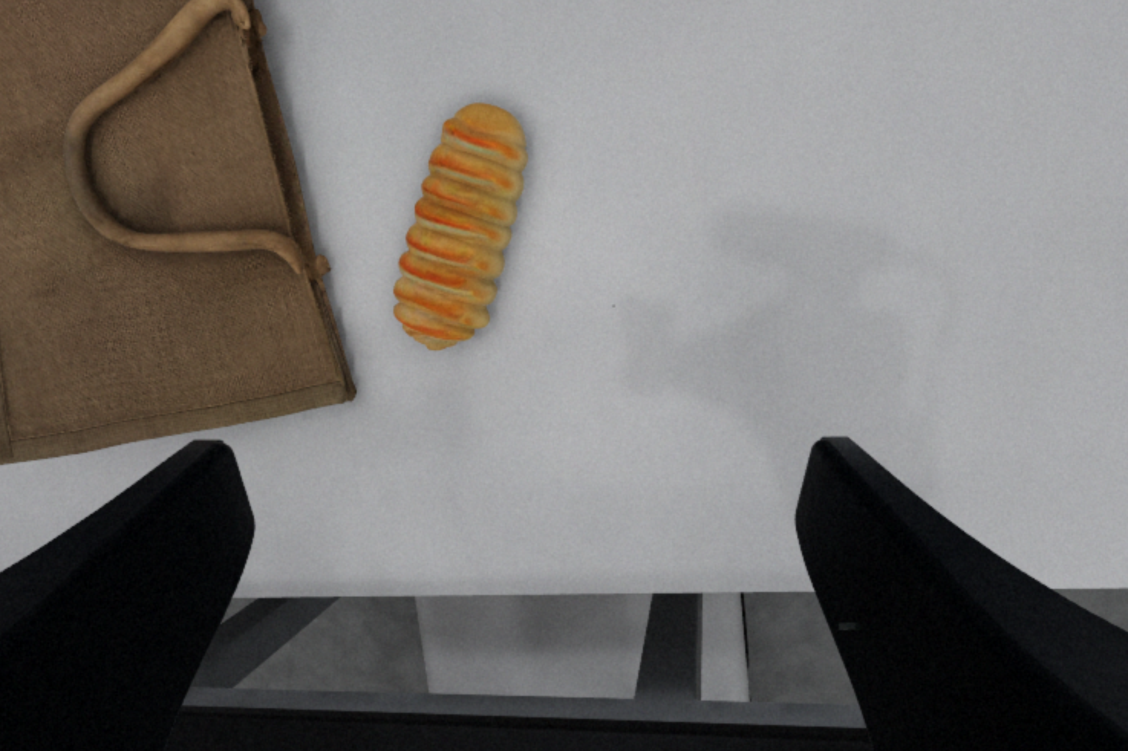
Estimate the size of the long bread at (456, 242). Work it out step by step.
Actual size: about 16.3 cm
Endpoints: (428, 348), (494, 105)
Apparent size = sqrt((494 - 428)^2 + (348 - 105)^2) = 252 px
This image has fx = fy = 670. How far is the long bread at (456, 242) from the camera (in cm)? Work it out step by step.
Depth = focal length * actual size / apparent size = 670 * 16.3 / 252 = 43.3 cm
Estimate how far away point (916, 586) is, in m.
0.086
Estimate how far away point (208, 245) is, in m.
0.458
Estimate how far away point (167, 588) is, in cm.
9.8
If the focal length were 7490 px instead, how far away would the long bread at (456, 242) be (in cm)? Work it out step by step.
Depth = focal length * actual size / apparent size = 7490 * 16.3 / 252 = 484.5 cm
